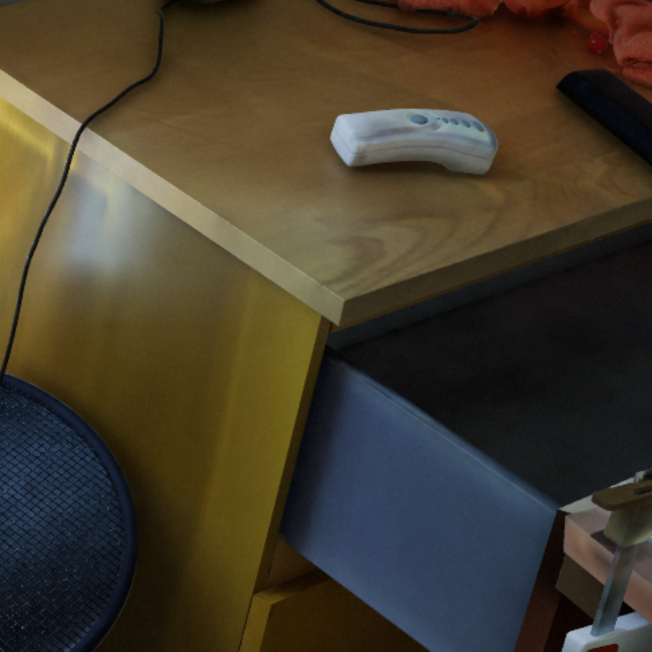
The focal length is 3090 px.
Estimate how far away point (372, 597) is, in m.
2.317
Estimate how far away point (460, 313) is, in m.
2.707
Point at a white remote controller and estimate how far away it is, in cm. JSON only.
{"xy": [356, 142], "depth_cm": 239.4}
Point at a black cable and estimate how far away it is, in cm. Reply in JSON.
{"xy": [350, 16], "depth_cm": 264.0}
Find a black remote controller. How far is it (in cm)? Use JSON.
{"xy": [620, 105], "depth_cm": 252.9}
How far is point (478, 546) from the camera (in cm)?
222.2
